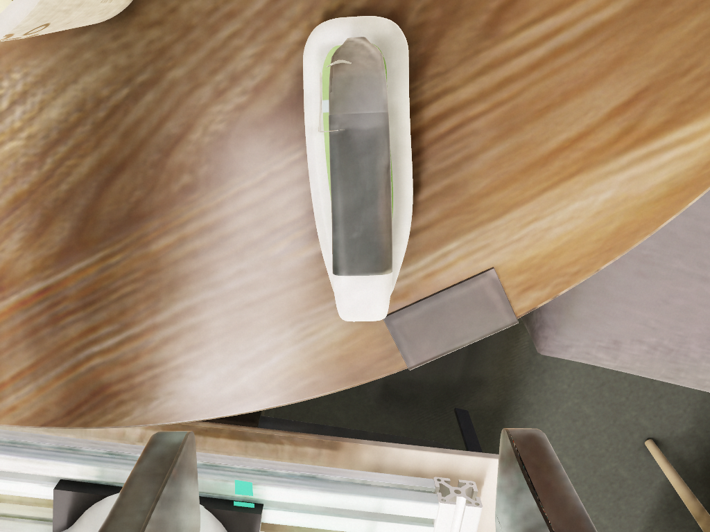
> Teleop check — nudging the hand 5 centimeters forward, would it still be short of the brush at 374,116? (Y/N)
Y
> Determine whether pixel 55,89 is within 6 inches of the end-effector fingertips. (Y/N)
N
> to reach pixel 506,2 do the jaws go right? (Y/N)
Y
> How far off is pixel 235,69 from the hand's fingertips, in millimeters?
184
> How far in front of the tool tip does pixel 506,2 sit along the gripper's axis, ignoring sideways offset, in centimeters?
16.7
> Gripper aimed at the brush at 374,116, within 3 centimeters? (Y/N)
N
